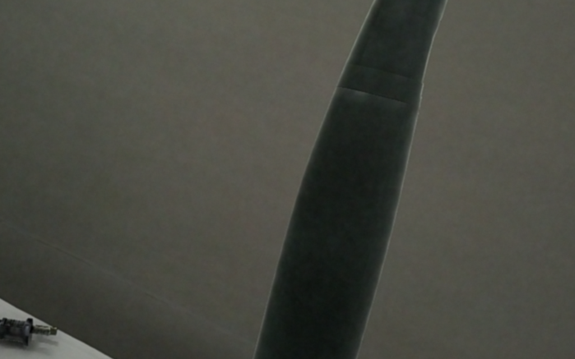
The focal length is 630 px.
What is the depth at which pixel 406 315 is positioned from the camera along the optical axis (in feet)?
2.673

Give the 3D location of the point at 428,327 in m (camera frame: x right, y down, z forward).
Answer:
(0.179, 0.188, 0.810)

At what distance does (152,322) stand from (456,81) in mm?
592

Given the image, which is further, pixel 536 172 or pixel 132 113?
pixel 132 113

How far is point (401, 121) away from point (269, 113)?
0.682m

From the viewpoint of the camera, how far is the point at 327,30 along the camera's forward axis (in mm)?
717

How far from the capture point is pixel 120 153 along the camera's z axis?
0.886m

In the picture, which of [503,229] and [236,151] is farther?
[236,151]

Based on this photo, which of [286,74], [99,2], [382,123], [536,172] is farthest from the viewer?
[99,2]

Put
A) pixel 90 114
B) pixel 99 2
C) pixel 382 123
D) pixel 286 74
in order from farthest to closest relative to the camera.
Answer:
pixel 90 114 → pixel 99 2 → pixel 286 74 → pixel 382 123

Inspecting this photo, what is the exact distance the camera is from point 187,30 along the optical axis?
77.9 cm

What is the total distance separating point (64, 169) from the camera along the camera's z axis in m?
0.934

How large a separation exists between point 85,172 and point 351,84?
873mm

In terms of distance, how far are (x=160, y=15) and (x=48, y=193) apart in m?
0.357

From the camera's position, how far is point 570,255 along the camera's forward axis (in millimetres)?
712

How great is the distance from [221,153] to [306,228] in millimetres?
725

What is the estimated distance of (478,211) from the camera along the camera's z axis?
2.399 ft

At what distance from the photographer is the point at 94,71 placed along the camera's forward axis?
2.795ft

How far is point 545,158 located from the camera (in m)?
0.683

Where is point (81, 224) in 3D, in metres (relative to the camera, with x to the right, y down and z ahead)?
(-0.315, 0.069, 0.962)

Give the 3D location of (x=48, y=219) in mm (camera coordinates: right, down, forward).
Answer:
(-376, 63, 984)

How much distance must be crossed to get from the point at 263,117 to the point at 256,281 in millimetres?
240

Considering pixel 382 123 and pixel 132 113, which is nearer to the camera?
pixel 382 123
